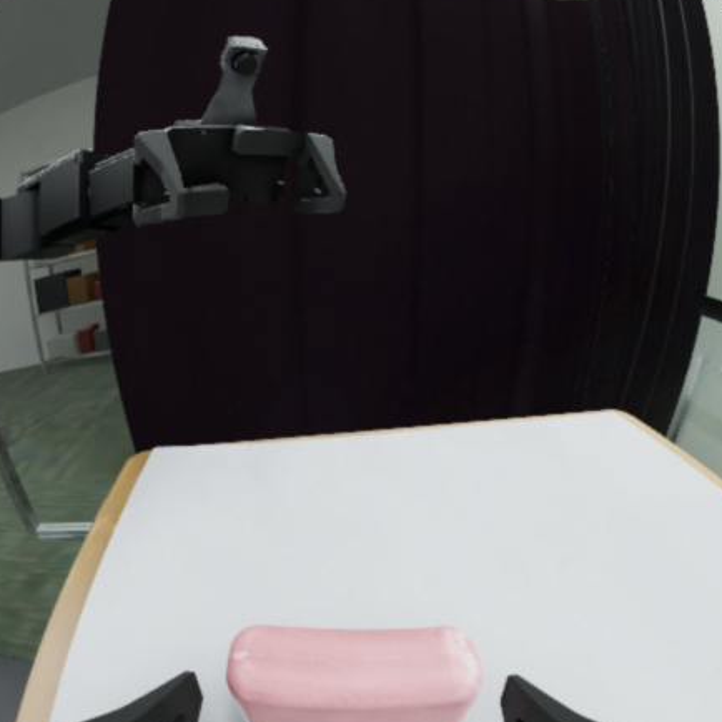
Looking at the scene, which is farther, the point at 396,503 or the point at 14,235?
the point at 14,235

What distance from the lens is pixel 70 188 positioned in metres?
0.337

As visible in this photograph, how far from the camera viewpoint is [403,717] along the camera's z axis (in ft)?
0.247

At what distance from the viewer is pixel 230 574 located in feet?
0.586

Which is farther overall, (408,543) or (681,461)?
(681,461)

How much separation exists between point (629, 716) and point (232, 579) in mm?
211

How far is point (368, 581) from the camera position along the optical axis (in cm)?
17.8

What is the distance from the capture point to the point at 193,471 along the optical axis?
0.275 meters

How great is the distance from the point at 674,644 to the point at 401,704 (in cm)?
16.4

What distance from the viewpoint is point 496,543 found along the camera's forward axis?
0.203 meters

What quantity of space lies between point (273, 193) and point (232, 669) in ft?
1.068

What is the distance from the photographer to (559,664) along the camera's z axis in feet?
0.391

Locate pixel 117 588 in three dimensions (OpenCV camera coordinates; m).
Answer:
(-0.138, 0.120, 0.158)

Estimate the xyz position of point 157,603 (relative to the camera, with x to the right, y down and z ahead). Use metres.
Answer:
(-0.108, 0.121, 0.153)

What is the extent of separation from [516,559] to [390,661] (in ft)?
0.446

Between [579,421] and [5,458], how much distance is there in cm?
139.7

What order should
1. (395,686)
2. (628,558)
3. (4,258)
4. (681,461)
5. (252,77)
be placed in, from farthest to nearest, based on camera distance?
1. (4,258)
2. (681,461)
3. (252,77)
4. (628,558)
5. (395,686)

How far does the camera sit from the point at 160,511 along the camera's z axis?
226 millimetres

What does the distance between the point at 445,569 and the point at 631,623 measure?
0.112m

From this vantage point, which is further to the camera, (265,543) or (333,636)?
(265,543)

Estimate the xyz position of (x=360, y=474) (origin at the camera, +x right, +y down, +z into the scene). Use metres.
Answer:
(-0.001, 0.083, 0.276)

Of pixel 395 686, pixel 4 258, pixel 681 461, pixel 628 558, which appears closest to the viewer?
pixel 395 686

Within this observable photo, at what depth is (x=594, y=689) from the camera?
10.2 centimetres
